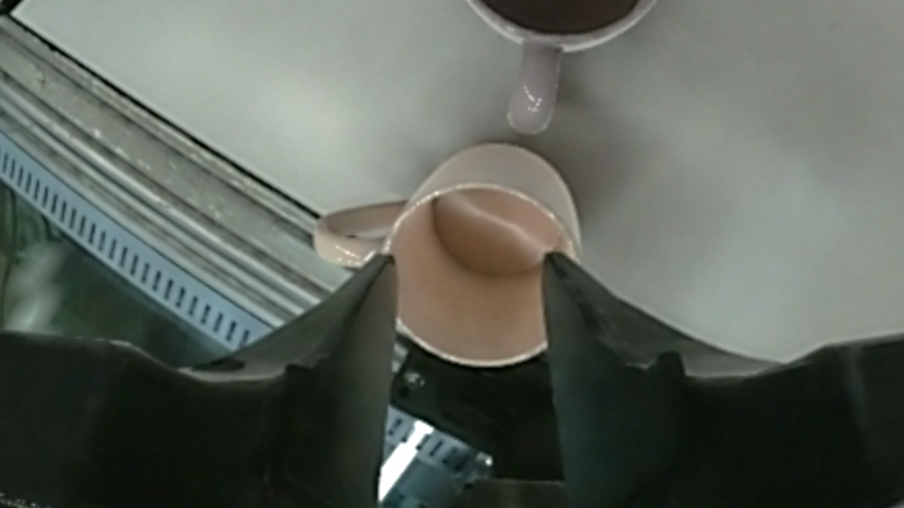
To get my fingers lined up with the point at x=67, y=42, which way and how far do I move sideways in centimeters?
28.4 centimeters left.
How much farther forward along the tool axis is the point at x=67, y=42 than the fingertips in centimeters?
Around 22.3 centimeters.
